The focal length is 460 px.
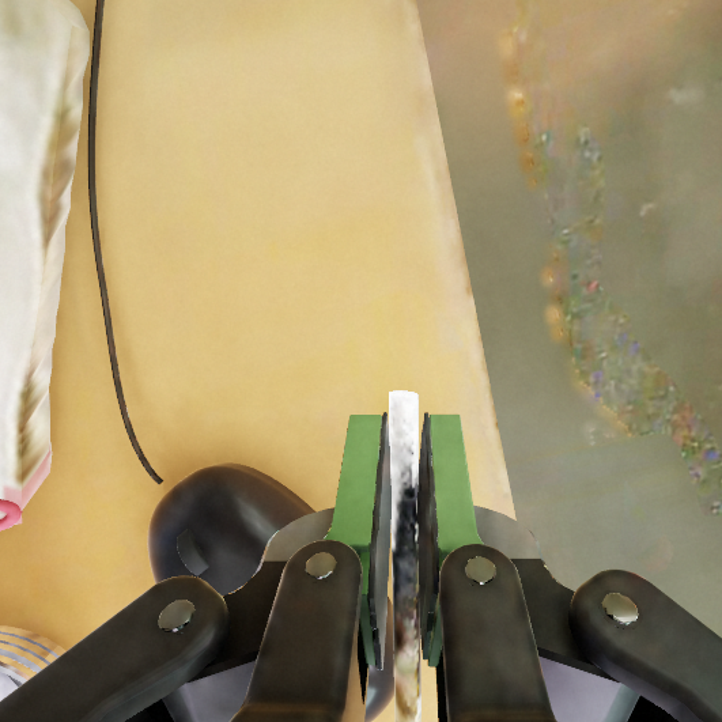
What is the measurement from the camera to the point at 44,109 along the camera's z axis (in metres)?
0.159

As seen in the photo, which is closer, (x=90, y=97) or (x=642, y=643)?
(x=642, y=643)

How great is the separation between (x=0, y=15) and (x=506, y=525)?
20.1 centimetres

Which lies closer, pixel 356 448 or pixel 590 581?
pixel 590 581

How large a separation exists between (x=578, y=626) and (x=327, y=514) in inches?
1.80

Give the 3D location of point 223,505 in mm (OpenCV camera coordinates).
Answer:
(-43, 49, 155)

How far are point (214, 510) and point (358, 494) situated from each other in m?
0.089

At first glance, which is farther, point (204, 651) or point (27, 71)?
point (27, 71)

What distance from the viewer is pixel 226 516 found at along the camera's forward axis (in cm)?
15.3

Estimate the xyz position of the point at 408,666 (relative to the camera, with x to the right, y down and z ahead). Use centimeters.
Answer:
(1.3, 7.7, 10.9)

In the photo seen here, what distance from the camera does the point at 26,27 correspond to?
15.8 cm

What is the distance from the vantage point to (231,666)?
0.063 metres

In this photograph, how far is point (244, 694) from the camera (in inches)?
2.59

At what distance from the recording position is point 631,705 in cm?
5.7

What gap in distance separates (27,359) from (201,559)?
0.281 feet

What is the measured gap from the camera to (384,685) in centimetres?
14.8

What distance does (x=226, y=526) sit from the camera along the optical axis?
152 mm
